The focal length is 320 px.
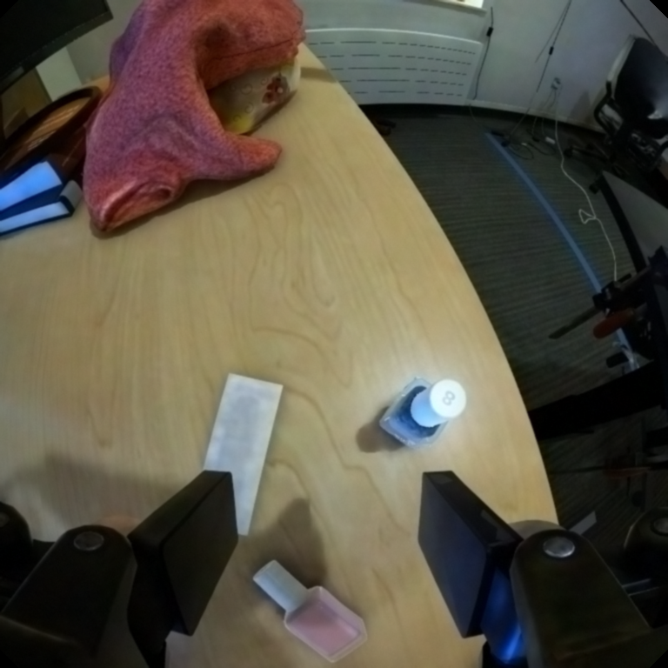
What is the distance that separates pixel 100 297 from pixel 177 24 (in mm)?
225

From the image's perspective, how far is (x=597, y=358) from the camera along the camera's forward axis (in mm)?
1007

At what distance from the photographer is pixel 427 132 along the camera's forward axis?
1496 millimetres

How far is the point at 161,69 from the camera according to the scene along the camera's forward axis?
14.5 cm

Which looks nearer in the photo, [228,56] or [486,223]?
[228,56]

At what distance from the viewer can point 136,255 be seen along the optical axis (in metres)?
0.226

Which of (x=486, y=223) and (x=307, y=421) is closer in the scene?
(x=307, y=421)

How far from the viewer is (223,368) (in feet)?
0.635

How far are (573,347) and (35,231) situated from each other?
154.3 centimetres

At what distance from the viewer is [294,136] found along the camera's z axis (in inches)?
11.35

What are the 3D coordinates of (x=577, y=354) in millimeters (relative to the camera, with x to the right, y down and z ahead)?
(977, 82, 1011)

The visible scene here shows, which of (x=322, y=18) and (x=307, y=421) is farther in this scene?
(x=322, y=18)

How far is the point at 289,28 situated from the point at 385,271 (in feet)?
0.886

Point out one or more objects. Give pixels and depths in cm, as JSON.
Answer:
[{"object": "flat strip", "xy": [231, 453], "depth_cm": 17.1}, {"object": "book", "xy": [58, 207], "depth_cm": 23.4}, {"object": "blue nail polish", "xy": [402, 431], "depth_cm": 15.7}, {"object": "red cloth", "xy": [138, 150], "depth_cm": 18.2}, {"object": "pink nail polish", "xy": [320, 624], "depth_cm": 11.4}]

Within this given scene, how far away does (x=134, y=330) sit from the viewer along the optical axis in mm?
201

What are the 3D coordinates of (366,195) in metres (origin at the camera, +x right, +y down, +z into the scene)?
(0.028, -0.120, 0.255)

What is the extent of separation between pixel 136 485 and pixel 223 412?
80 millimetres

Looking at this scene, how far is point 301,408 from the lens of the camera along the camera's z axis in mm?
186
